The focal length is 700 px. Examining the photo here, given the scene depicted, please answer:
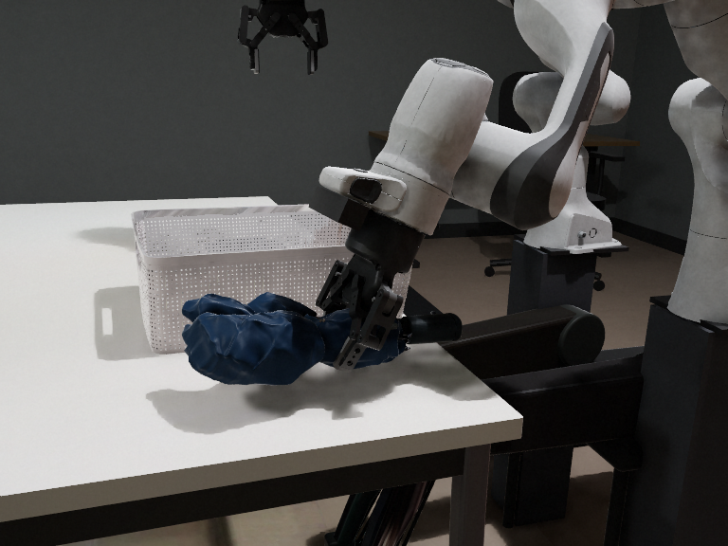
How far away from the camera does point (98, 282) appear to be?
1120mm

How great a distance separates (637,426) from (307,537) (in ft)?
2.766

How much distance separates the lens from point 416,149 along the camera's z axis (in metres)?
0.701

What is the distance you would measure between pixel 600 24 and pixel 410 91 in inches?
9.69

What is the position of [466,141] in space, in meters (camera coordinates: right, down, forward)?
(0.105, -0.134, 0.712)

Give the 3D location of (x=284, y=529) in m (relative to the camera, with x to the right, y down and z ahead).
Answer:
(-0.196, 0.634, 1.728)

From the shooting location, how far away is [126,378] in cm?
77.8

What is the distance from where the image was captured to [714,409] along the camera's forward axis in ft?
3.788

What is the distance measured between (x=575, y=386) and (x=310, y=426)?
708 mm

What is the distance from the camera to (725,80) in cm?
101.2

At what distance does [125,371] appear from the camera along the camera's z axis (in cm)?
79.7

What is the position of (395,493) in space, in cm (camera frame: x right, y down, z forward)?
(6.0, 41.3, 131.2)

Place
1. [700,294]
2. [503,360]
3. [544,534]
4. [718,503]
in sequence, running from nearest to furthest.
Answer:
[700,294]
[718,503]
[503,360]
[544,534]

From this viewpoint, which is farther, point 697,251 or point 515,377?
point 515,377

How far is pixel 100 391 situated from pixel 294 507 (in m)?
1.177

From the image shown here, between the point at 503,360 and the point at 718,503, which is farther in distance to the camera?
the point at 503,360

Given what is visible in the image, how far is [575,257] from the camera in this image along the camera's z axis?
1591mm

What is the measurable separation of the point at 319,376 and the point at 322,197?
0.209 m

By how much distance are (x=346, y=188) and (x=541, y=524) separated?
54.71 inches

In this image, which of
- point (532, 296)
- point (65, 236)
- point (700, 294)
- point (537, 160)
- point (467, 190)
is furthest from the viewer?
point (532, 296)

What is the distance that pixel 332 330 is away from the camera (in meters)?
0.721

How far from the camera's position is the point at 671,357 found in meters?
1.190

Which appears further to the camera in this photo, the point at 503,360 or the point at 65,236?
the point at 503,360
